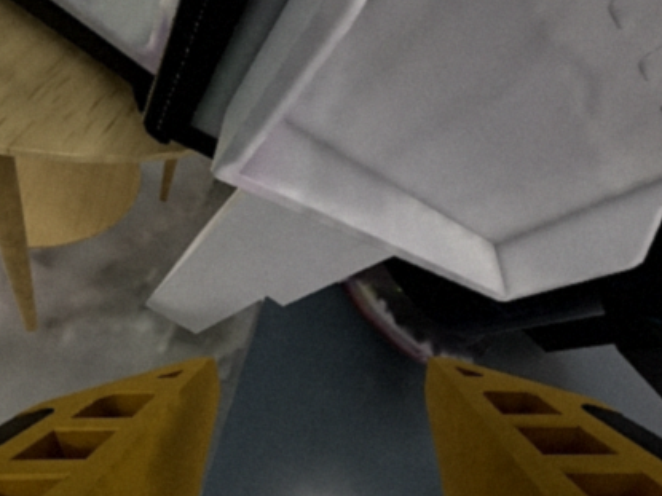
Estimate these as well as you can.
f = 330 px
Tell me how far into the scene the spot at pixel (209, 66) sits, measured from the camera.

18.6 centimetres

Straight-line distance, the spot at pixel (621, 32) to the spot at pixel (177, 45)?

24.3 centimetres

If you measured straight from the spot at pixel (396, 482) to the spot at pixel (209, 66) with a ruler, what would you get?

136.3 centimetres

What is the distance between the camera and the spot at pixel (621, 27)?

16.8 centimetres

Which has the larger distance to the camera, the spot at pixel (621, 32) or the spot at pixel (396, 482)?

the spot at pixel (396, 482)

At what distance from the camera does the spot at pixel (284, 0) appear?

16.1 centimetres

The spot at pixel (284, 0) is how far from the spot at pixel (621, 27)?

17.5 centimetres

